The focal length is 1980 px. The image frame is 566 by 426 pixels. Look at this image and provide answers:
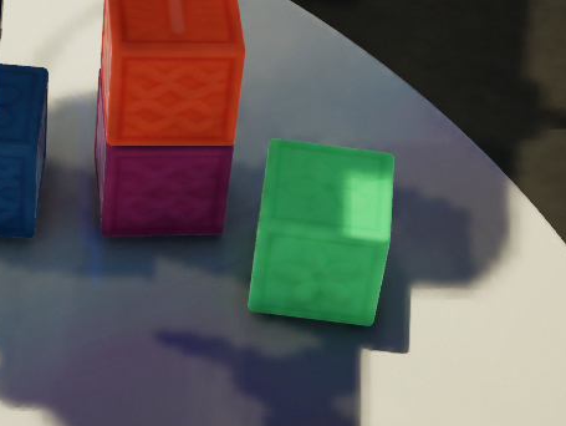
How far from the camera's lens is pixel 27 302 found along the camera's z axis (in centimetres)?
83.7

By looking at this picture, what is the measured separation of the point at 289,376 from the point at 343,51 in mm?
213

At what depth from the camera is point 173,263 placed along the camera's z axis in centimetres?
86.1

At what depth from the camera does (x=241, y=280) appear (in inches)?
33.79

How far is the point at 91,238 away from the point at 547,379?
0.206 m

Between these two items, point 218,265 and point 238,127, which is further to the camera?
point 238,127

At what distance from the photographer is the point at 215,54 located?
799mm

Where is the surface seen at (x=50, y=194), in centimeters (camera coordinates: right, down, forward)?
(-10.3, -0.8, 88.3)

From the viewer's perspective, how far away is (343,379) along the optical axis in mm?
825

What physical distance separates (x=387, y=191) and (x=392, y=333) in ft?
0.206

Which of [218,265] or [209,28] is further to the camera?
[218,265]

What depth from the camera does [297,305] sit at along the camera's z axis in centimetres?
84.0

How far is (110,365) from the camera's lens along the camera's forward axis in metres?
0.817

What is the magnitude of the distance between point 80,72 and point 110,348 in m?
0.172

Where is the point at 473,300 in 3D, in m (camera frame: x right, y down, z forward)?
(0.083, 0.038, 0.864)

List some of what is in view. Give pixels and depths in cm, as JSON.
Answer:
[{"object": "green cube", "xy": [326, 201], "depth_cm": 82.1}, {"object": "orange cube", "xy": [147, 74], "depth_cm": 80.2}, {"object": "magenta cube", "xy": [202, 189], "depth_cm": 85.3}]

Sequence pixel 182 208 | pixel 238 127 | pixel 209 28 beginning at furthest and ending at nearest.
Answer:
pixel 238 127 → pixel 182 208 → pixel 209 28

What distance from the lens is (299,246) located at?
2.673 feet
